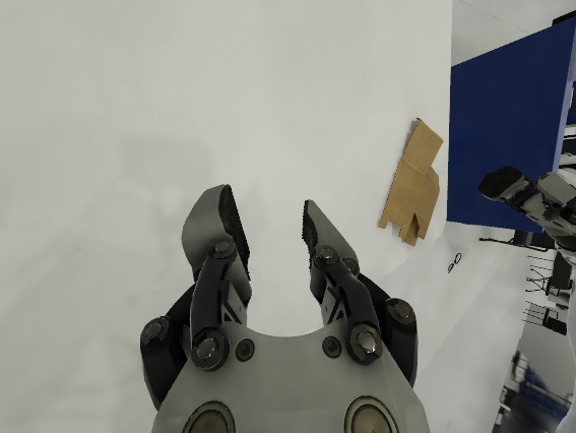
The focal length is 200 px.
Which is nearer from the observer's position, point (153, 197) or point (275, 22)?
point (153, 197)

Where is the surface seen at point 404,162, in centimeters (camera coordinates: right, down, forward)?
(22.5, -10.3, 38.2)

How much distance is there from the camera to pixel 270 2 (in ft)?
0.715

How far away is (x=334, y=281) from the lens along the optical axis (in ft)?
0.240

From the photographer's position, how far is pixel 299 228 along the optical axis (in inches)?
10.83

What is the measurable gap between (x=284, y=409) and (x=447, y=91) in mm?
631

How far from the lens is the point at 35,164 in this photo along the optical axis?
14.4cm

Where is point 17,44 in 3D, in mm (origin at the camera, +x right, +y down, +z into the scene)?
(-179, -114, 134)

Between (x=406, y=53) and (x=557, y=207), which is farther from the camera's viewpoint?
(x=406, y=53)

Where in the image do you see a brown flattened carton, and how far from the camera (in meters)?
[412, 200], 0.396 meters

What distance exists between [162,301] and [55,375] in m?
0.086

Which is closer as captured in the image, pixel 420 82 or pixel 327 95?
pixel 327 95

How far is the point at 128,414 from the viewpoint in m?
0.194

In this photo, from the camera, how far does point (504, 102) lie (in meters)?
0.675

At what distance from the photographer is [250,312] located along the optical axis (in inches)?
9.87

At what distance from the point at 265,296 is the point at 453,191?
3.294ft

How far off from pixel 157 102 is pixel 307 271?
25.9 centimetres

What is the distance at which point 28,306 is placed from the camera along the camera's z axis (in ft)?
0.495
